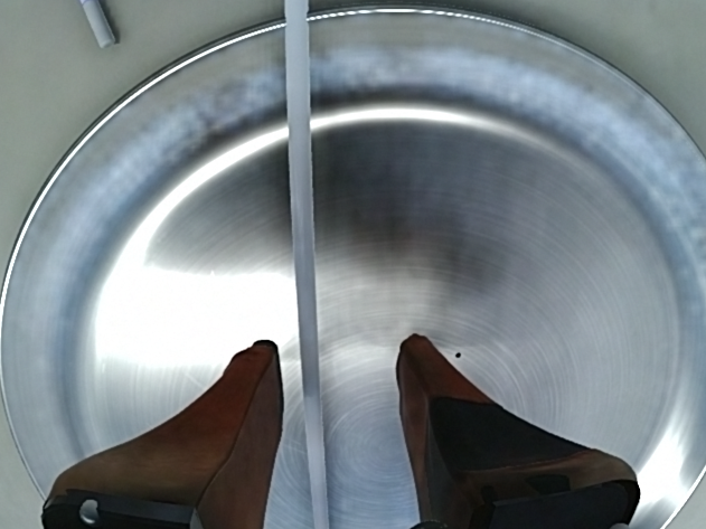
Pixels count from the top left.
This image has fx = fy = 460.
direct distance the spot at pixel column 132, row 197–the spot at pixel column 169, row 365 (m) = 0.05
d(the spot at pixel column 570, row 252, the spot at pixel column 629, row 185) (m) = 0.03
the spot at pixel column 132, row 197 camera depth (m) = 0.12
